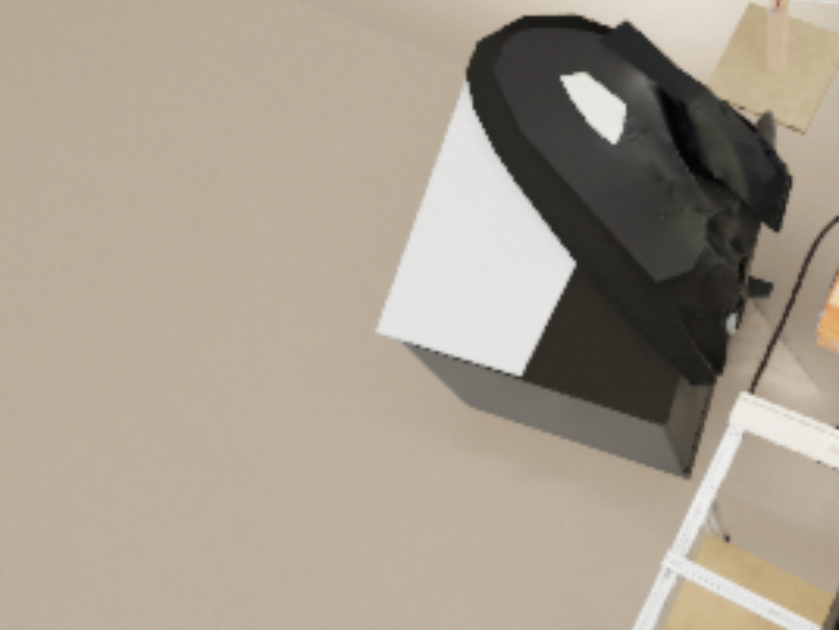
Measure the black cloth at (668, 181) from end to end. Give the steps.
Real size ≈ 48.5 cm
Edge pixels: (523, 16), (748, 272)
Apparent size = √((748 - 523)² + (272 - 16)²) = 341 px
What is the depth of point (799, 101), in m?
2.511
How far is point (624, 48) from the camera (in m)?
2.074
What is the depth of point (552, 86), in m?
2.091
